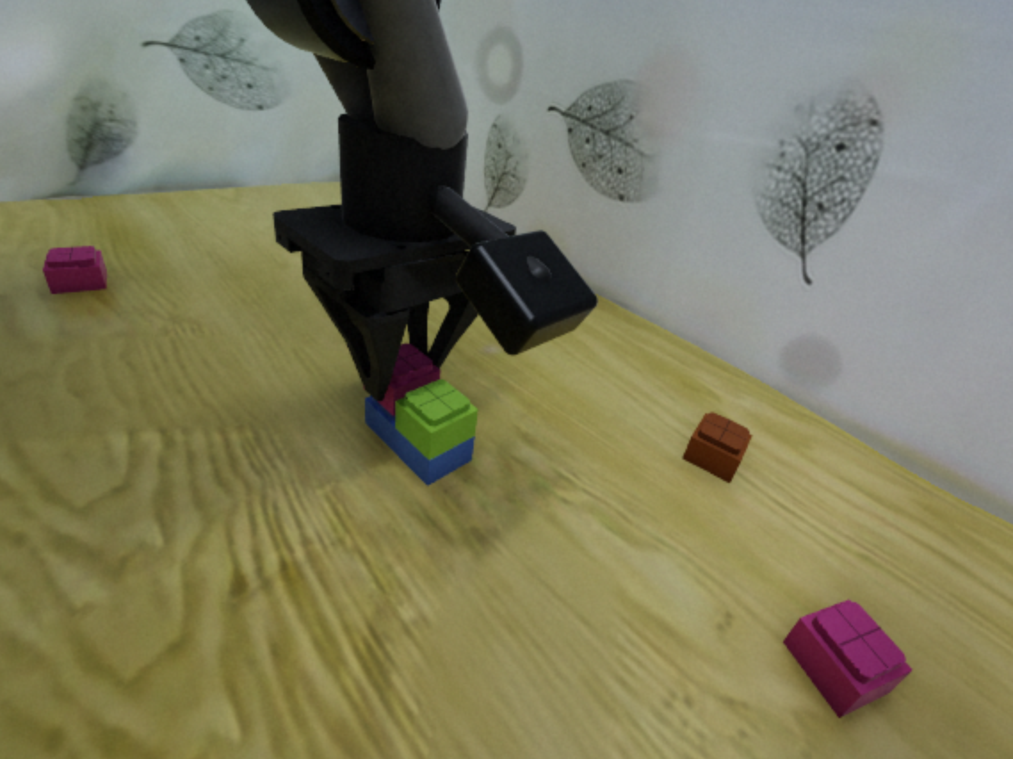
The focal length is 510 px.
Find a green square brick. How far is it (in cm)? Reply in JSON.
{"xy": [429, 405], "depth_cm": 26.7}
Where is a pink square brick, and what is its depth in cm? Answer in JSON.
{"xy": [864, 667], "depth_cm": 20.2}
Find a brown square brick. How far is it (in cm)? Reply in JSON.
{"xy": [714, 440], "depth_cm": 31.3}
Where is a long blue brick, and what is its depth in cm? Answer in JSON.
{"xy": [408, 455], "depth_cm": 28.1}
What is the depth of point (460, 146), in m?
0.22
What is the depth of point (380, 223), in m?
0.22
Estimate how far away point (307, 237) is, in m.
0.21
